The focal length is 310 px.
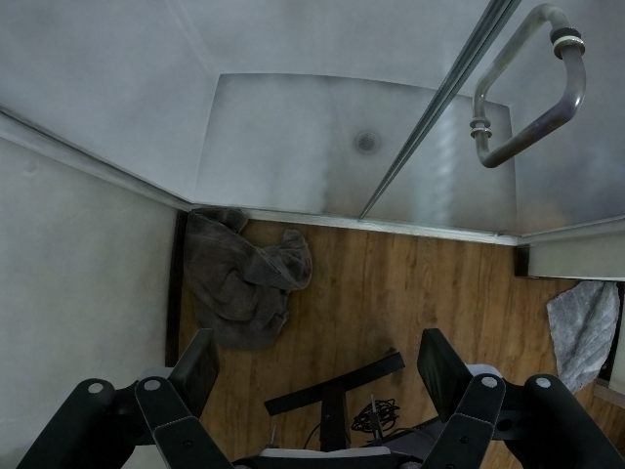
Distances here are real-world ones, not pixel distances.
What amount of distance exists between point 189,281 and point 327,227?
0.637 m

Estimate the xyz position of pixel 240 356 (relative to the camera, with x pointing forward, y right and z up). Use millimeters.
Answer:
(1273, -315, -533)

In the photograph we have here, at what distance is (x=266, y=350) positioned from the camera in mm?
1271

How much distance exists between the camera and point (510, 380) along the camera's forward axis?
119.5 centimetres

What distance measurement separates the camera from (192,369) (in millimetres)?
93

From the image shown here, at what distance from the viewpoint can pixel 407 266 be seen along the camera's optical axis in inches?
50.29

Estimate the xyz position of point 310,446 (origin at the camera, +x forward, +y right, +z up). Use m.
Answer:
(1.216, -0.011, -0.979)

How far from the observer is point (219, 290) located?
4.034 feet

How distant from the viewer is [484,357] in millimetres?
1217

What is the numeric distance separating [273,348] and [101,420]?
1.284m

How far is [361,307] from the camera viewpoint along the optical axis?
4.168 feet

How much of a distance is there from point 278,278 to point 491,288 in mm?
953

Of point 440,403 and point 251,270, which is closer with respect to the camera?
point 440,403

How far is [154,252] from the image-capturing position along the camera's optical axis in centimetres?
106.9

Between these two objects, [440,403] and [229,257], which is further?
[229,257]

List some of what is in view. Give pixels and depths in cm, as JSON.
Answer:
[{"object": "crumpled bath mat", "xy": [234, 277], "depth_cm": 124.5}]

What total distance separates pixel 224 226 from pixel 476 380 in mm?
1275

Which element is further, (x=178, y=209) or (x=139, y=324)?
(x=178, y=209)
